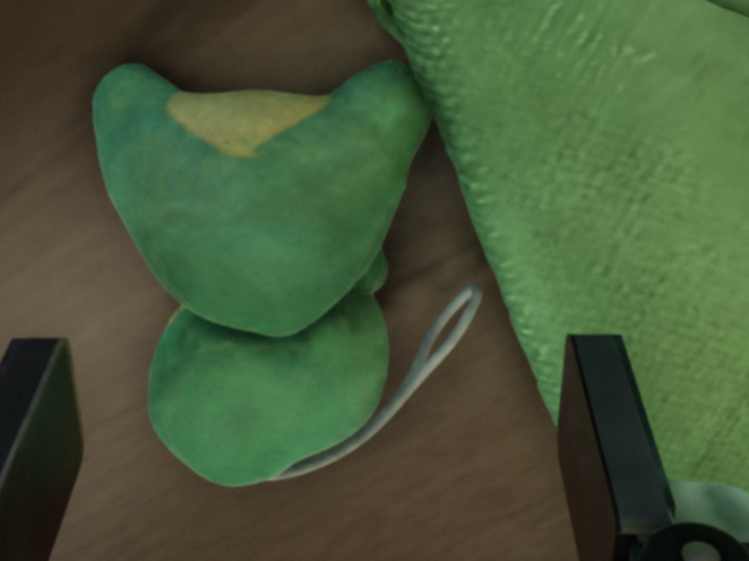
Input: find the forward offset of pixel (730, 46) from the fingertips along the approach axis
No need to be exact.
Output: 3 centimetres
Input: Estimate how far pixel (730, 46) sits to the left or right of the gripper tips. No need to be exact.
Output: right 6 centimetres
